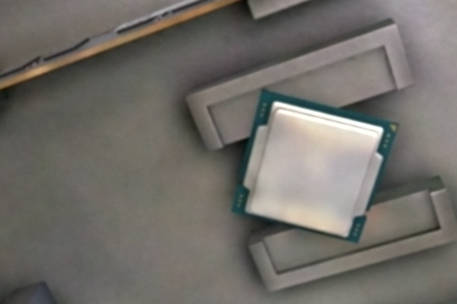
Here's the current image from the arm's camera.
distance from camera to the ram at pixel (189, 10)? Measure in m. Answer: 0.135m
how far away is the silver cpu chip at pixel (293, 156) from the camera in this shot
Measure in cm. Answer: 16.3cm
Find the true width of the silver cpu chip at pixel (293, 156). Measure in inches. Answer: 1.5in
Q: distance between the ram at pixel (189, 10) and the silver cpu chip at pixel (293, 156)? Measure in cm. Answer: 5.0cm
